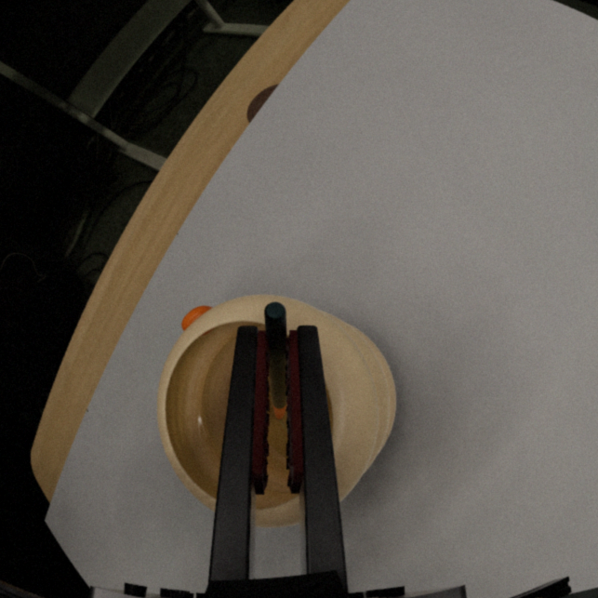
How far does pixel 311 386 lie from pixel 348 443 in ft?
0.165

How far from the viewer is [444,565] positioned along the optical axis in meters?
0.168

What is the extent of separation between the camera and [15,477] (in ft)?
3.086

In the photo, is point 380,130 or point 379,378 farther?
point 380,130

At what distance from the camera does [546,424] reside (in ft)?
0.547

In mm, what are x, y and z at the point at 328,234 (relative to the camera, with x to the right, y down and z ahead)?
(20, -44, 240)

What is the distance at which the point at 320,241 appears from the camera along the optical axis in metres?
0.241

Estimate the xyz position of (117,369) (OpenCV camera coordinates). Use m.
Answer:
(-0.165, 0.064, 0.291)

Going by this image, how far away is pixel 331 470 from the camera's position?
66 mm

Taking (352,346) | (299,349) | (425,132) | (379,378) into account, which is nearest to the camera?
(299,349)

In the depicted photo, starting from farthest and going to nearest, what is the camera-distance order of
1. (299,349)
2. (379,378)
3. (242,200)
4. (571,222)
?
(242,200) > (571,222) > (379,378) > (299,349)

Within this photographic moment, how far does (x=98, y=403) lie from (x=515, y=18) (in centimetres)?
53.8

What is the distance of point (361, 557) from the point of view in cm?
18.8

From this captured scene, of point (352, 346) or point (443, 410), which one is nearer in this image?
point (352, 346)

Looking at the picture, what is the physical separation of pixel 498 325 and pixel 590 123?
0.176m

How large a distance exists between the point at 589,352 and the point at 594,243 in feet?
0.227

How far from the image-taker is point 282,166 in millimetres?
264

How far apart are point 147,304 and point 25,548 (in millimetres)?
1205

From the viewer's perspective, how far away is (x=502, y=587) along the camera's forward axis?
149mm

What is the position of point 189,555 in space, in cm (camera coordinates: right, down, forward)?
(-8.8, 21.3, 23.2)

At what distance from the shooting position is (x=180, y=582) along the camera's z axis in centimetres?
22.9

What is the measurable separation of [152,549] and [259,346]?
0.289m

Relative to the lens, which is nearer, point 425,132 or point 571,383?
point 571,383
